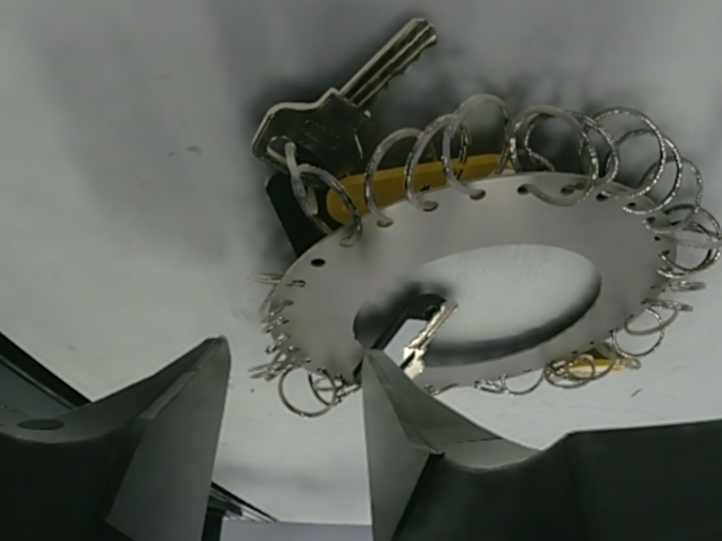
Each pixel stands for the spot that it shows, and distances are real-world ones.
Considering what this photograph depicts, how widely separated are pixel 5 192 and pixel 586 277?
0.20 meters

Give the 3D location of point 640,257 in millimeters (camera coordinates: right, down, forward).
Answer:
(87, -5, 144)

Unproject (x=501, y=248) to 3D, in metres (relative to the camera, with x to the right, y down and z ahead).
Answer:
(0.045, -0.007, 0.159)

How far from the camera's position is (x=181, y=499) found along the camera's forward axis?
9.5 centimetres

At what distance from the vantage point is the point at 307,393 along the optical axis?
270mm

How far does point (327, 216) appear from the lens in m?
0.14

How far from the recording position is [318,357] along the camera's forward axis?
0.612 feet

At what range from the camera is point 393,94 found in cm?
11.1

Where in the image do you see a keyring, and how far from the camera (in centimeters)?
(340, 286), 14.5 centimeters

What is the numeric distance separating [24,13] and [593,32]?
0.12m

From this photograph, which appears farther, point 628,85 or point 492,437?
point 628,85

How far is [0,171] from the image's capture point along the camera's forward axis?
4.90 inches

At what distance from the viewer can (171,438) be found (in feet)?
0.29

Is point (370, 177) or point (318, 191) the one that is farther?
point (318, 191)

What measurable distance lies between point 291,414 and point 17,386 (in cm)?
18.7

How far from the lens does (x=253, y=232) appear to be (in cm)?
15.3

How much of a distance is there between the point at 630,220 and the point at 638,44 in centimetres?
4.9

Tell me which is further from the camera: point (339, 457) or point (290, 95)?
point (339, 457)
